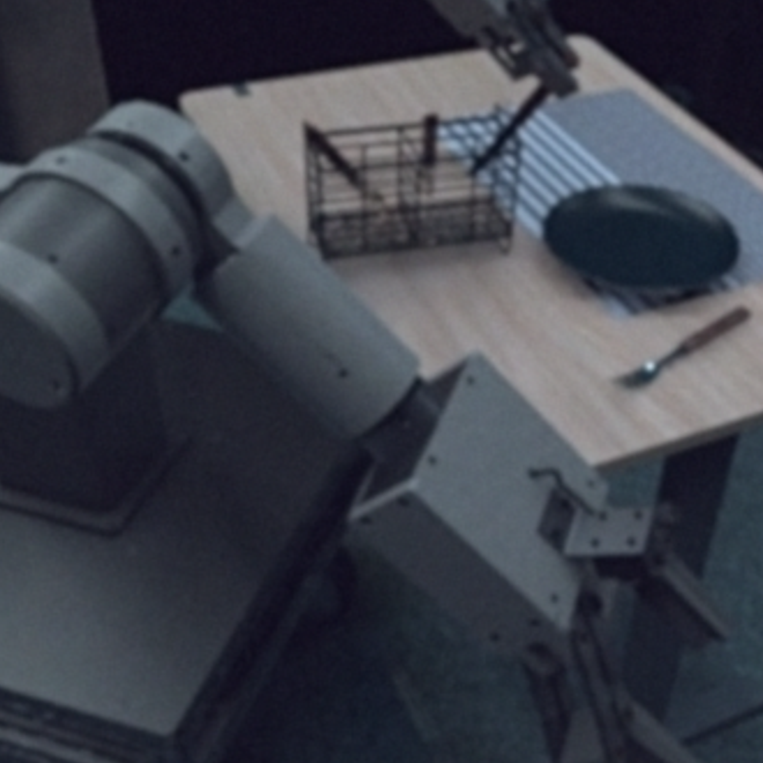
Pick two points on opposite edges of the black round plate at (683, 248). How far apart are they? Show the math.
True size ≈ 21.0 cm
Edge pixels: (543, 238), (739, 238)
Size in the image = 739 - 543 = 196 px
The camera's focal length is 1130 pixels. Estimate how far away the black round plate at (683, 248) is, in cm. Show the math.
Depth = focal length · true size / size in the image = 1130 · 21.0 / 196 = 121.1 cm
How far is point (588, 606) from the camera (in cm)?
48.6
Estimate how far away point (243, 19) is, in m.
2.39
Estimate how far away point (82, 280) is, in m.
0.36
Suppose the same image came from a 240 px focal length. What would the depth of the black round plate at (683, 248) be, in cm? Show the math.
Depth = focal length · true size / size in the image = 240 · 21.0 / 196 = 25.7 cm
